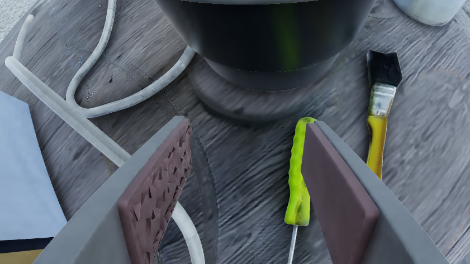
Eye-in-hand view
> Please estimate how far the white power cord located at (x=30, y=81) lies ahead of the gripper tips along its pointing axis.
About 4.0 centimeters, forward only.
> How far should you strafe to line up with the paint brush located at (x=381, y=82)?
It comes to 10.8 centimeters to the right.
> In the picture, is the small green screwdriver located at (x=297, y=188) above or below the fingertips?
The small green screwdriver located at (x=297, y=188) appears below the fingertips in the picture.
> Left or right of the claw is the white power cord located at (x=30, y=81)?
My answer: left.
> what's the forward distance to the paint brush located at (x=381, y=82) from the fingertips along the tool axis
The paint brush located at (x=381, y=82) is 11.3 centimeters ahead.
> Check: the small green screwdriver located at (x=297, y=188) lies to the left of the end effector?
No
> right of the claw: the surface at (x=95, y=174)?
No
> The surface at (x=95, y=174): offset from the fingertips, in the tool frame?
The hand-frame displacement from the fingertips to the surface at (x=95, y=174) is 13.9 centimeters to the left, 6.7 centimeters down and 10.1 centimeters forward.
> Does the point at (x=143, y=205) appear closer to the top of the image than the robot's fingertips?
No.
